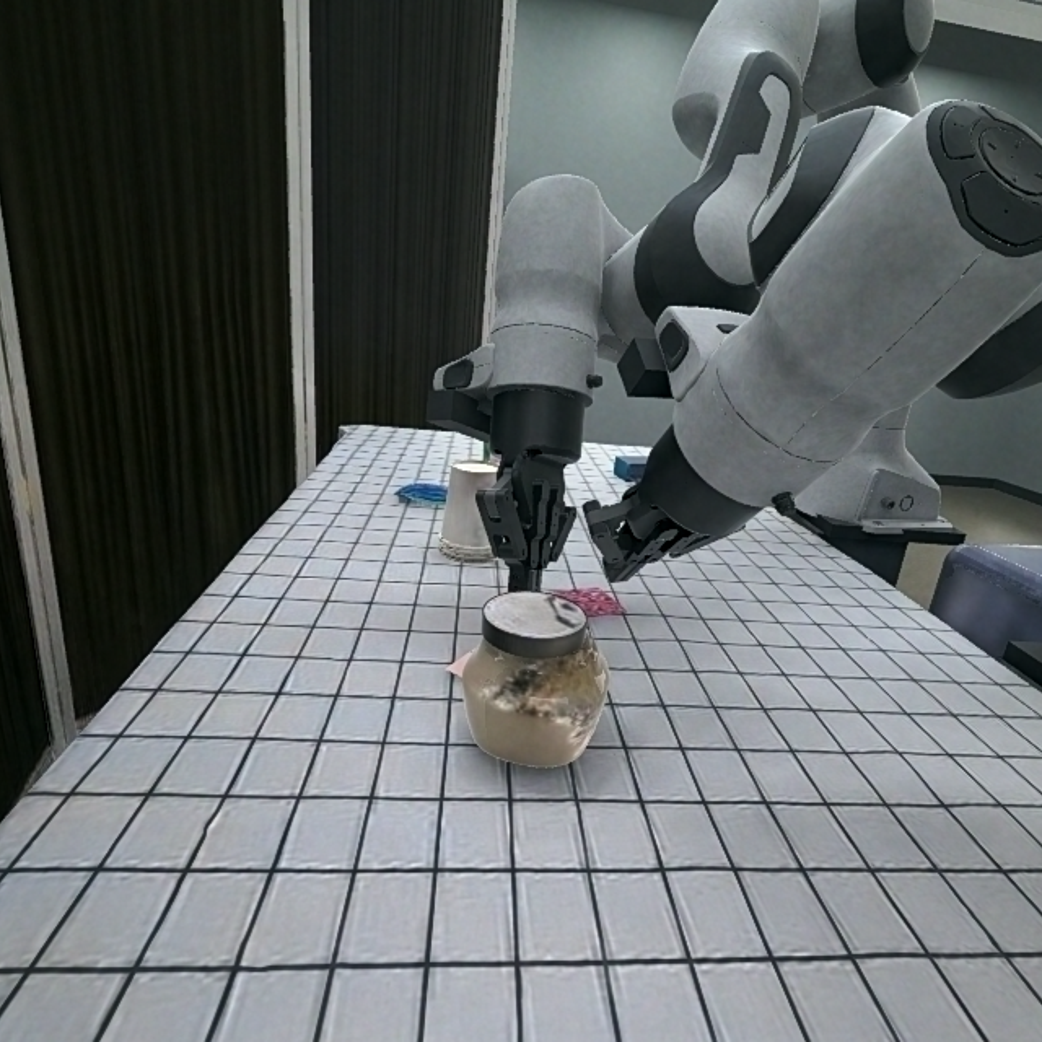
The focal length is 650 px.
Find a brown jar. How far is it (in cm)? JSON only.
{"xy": [557, 700], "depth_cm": 36.7}
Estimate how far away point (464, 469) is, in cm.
67.8
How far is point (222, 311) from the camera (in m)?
1.220
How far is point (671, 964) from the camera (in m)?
0.280
